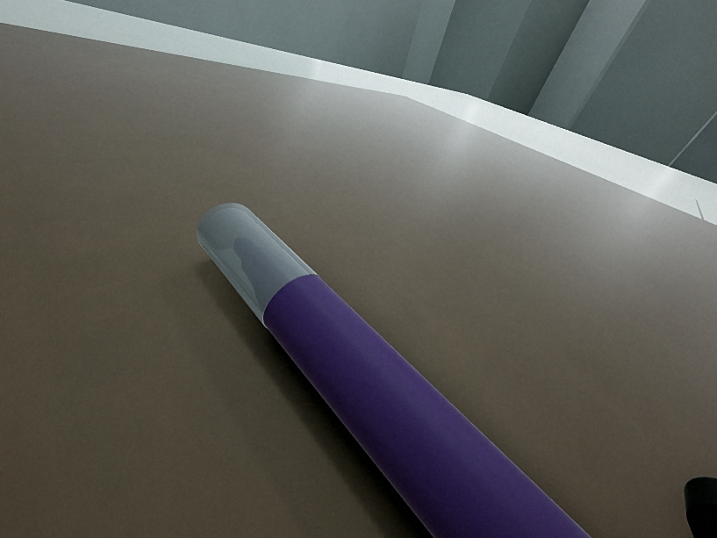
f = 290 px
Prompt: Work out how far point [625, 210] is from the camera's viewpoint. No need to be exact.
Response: ~10 inches

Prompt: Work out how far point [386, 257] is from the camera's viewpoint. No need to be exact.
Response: ~4 inches

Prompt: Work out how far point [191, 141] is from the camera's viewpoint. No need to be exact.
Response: ~6 inches

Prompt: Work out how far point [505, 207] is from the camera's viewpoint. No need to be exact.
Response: ~7 inches

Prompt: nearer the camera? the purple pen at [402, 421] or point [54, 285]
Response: the purple pen at [402, 421]

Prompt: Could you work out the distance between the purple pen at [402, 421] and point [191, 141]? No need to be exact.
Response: ~6 inches

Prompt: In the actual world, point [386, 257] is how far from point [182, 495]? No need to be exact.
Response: ~3 inches

